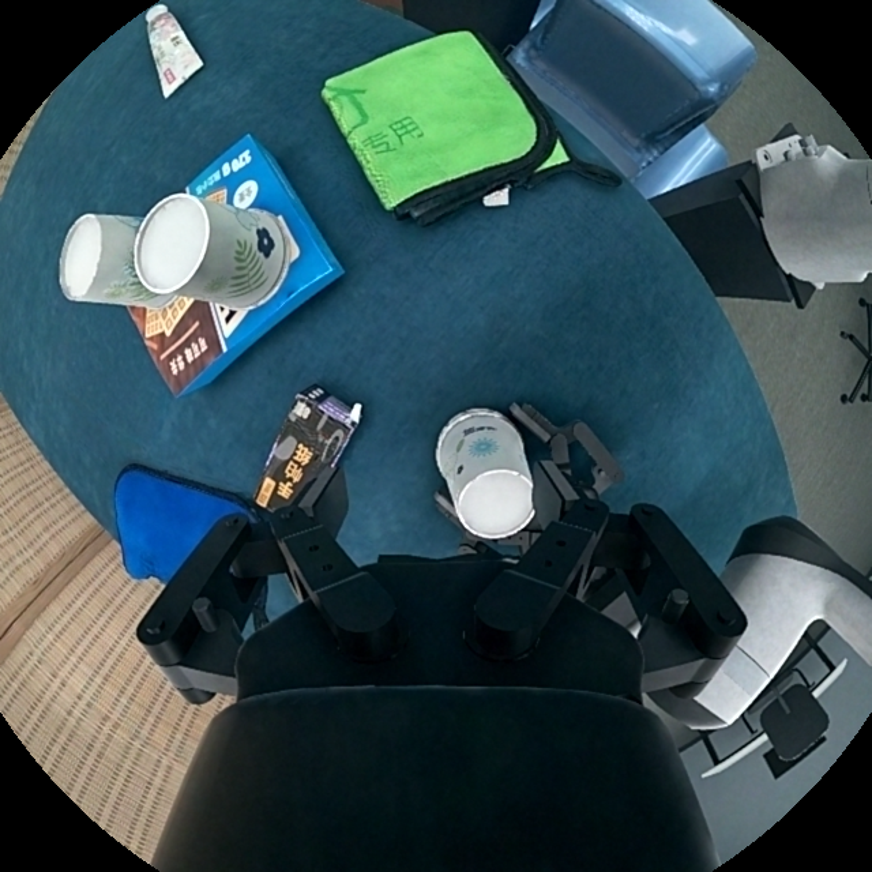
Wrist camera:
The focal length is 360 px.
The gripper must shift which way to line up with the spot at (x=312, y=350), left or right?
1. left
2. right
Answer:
1
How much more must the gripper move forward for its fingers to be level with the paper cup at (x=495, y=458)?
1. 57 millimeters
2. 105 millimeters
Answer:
1
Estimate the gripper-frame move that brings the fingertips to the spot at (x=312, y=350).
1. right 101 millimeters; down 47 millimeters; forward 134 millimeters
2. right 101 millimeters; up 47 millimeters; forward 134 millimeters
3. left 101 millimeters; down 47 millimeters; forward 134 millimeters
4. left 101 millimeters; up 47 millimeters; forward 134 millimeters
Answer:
4
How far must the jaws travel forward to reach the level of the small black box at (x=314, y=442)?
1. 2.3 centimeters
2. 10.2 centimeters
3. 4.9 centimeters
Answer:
2
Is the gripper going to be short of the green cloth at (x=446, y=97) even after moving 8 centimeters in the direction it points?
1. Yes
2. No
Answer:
1
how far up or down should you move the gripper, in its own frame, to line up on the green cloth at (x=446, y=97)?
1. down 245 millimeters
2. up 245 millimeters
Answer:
2
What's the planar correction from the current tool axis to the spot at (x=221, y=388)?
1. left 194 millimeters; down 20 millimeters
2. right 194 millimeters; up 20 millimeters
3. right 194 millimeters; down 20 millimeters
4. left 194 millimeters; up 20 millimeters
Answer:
4
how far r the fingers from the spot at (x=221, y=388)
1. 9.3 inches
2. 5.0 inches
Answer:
1
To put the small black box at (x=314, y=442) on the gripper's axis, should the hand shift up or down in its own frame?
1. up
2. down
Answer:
2
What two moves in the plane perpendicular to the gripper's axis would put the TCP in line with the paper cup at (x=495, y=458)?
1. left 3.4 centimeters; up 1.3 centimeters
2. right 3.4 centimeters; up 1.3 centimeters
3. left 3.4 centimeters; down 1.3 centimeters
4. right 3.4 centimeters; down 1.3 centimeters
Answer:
4
